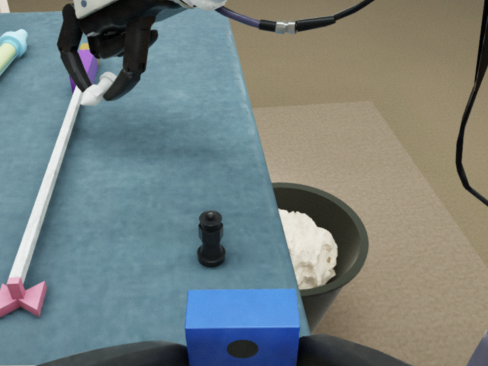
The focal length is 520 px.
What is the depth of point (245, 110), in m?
0.580
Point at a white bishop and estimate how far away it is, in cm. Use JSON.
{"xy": [96, 97], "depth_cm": 47.3}
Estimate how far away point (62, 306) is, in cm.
36.6
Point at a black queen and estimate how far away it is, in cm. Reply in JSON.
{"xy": [208, 227], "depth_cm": 37.2}
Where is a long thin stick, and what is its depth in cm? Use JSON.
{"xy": [12, 294], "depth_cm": 35.6}
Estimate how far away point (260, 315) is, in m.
0.127
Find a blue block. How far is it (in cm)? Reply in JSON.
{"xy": [244, 344], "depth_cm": 12.9}
